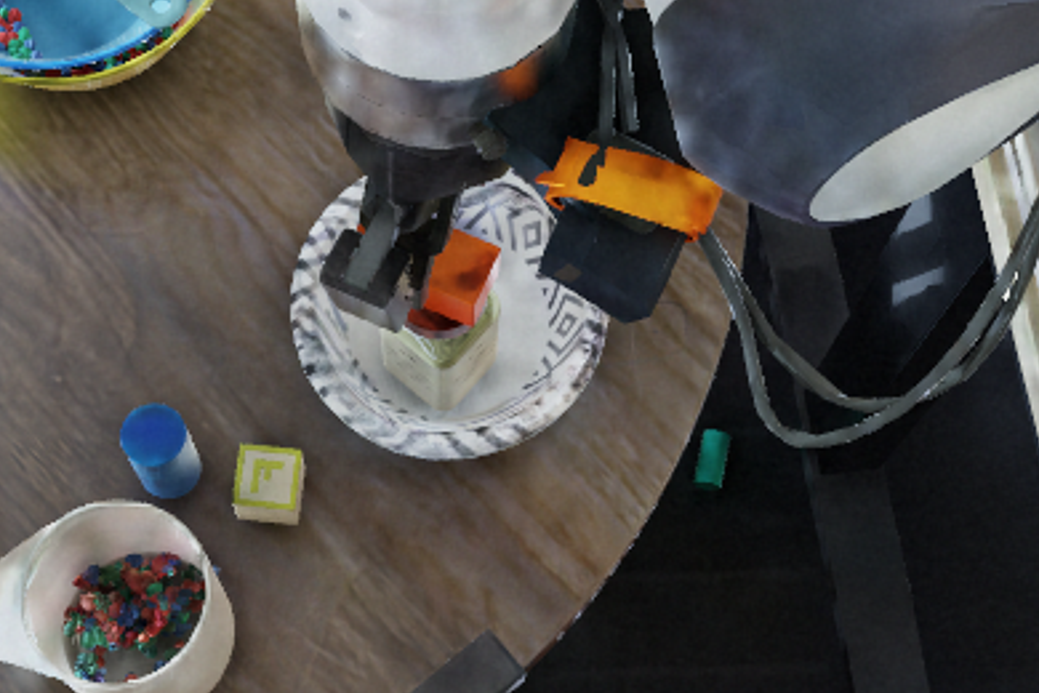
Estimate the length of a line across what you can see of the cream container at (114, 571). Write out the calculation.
Real size ≈ 8.0 cm
Endpoints: (68, 684), (143, 503)
Size in pixels = √((143 - 68)² + (684 - 503)²) = 196 px
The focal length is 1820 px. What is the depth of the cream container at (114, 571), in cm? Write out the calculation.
Depth = focal length × real size / size in pixels = 1820 × 8.0 / 196 = 74.3 cm
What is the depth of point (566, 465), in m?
0.88
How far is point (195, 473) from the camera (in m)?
0.86
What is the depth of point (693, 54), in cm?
46.2
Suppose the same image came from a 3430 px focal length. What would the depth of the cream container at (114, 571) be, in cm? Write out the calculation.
Depth = focal length × real size / size in pixels = 3430 × 8.0 / 196 = 140.0 cm
